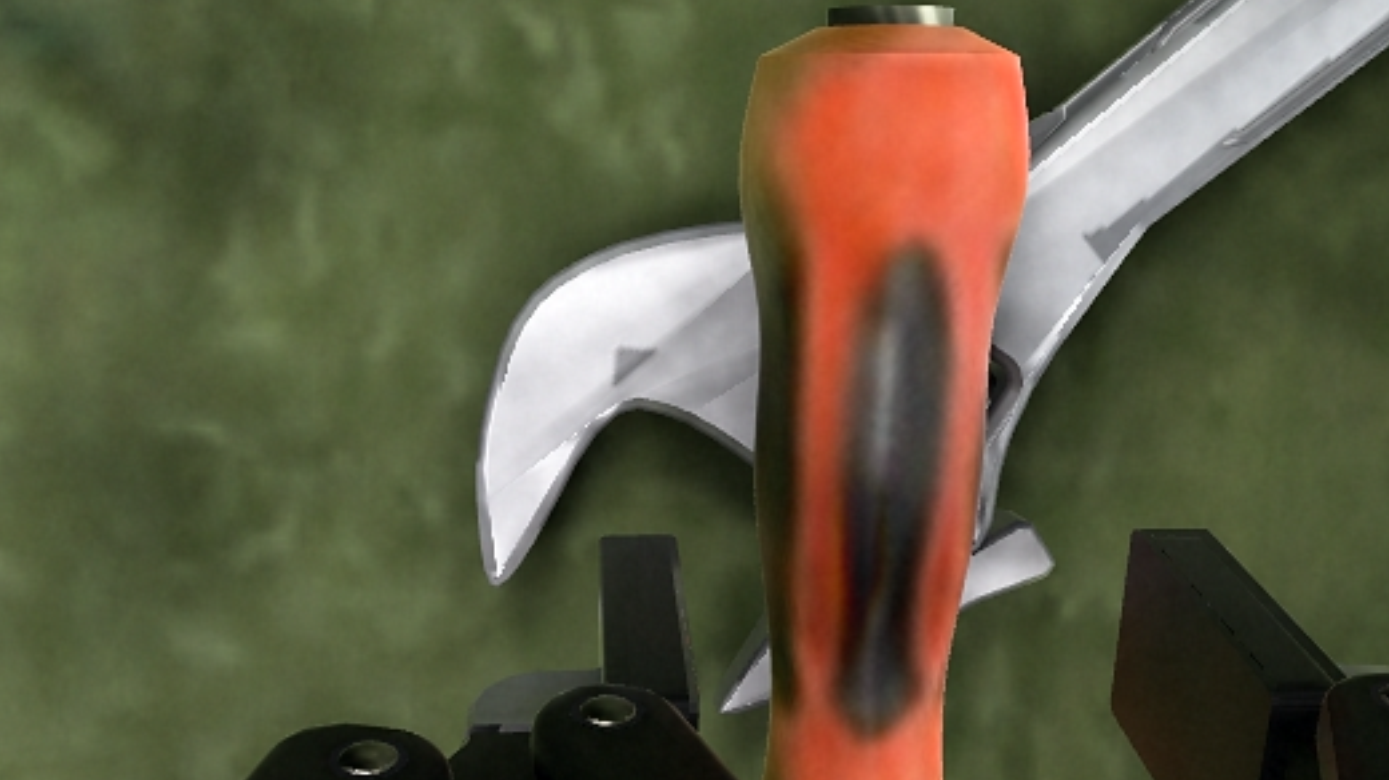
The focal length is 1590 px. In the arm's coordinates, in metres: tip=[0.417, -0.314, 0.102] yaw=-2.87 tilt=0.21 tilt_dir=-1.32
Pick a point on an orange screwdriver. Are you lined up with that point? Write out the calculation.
Orange screwdriver: pixel (850, 153)
Going straight down, the gripper lands at: (881, 591)
Error right in the image: about -0.006 m
Error up in the image: about 0.047 m
Image right, in the arm's axes = (cos(yaw), sin(yaw)) = (cos(-2.87), sin(-2.87)) = (-0.963, -0.268)
Image up, in the arm's axes = (-sin(yaw), cos(yaw)) = (0.268, -0.963)
Move = error right * image right + error up * image up = -0.006 * (-0.963, -0.268) + 0.047 * (0.268, -0.963) = (0.018, -0.044) m
New position = tip + move = (0.417, -0.314) + (0.018, -0.044) = (0.435, -0.358) m
Distance to move = sqrt(0.018^2 + (-0.044)^2) = 0.048 m
Lined up (within 0.02 m)? 0.048 >= 0.02, so no
